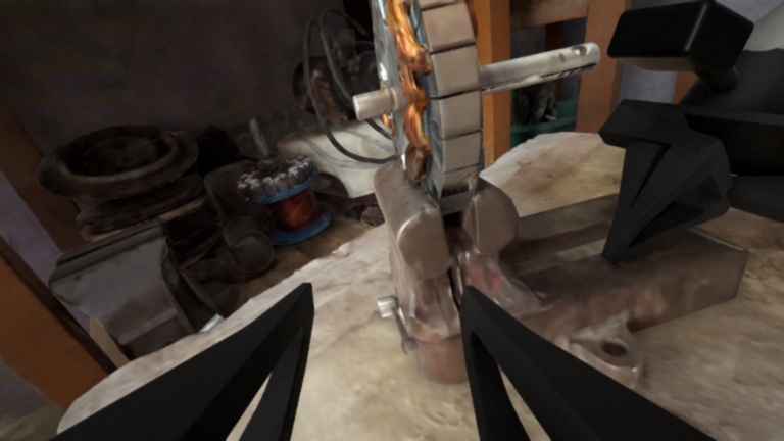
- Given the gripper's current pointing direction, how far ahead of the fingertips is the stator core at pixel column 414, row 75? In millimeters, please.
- Roughly 75 millimeters
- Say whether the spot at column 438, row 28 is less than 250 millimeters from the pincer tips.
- Yes
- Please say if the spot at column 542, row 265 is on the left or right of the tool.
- Right
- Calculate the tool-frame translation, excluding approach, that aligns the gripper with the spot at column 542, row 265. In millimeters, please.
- Right by 123 millimeters, then down by 80 millimeters
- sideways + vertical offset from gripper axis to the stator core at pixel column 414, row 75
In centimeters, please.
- Right by 1.3 centimeters, then up by 6.4 centimeters
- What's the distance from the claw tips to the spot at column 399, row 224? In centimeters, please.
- Roughly 6.5 centimeters
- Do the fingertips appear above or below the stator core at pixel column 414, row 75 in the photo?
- Below
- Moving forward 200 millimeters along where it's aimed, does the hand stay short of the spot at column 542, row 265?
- No
